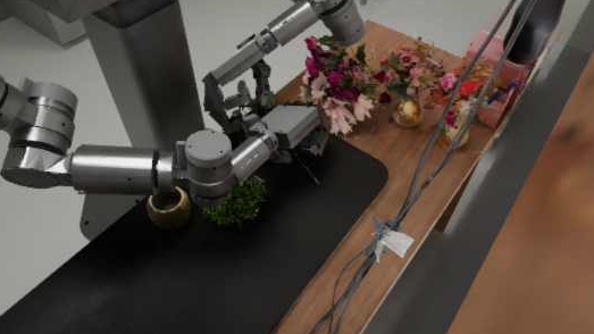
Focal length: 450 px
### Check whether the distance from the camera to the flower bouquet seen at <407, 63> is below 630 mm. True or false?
False

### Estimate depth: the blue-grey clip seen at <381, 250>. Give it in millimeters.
706 mm

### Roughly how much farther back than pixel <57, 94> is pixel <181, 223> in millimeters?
161 mm

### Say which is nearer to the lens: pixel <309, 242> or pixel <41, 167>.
Pixel <41, 167>

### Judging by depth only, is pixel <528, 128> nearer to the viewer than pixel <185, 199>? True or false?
False

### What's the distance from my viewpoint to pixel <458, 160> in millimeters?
999 mm

